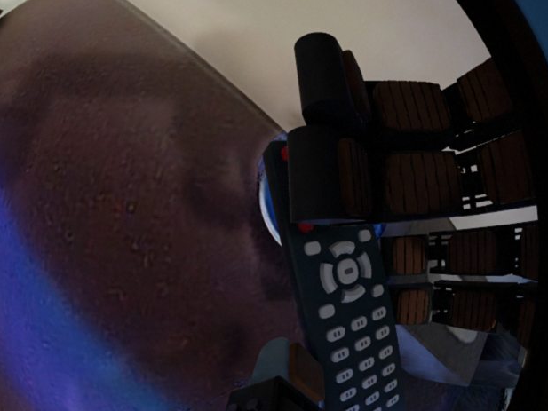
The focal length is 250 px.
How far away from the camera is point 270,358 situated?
0.075 metres

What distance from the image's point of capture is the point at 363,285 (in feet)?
0.326

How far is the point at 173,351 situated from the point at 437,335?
0.663 ft

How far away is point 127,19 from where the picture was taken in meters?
0.224

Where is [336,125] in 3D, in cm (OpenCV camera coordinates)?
(1.5, -2.0, 5.8)

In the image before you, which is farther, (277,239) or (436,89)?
(277,239)

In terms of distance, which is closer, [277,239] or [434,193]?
[434,193]

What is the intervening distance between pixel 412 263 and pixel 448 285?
24 mm

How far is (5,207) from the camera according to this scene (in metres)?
0.128

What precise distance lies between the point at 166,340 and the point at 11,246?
0.523 feet

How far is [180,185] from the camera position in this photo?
0.195 metres

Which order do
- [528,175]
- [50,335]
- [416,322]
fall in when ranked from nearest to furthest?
[528,175]
[416,322]
[50,335]

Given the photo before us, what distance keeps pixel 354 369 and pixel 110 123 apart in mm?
255

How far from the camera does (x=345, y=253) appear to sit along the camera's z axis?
0.330ft

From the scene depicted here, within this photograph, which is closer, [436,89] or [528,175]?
[528,175]

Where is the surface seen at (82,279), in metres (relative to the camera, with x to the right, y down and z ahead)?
(-0.147, 0.057, 0.145)

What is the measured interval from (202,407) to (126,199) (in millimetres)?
177

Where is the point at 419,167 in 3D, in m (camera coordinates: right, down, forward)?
(0.041, -0.011, 0.062)

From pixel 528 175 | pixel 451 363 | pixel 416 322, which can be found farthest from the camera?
pixel 451 363

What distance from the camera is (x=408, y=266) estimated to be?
0.334 ft

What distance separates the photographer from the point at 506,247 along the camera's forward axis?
0.068 metres

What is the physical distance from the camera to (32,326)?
4.49 inches

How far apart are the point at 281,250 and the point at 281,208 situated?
118mm
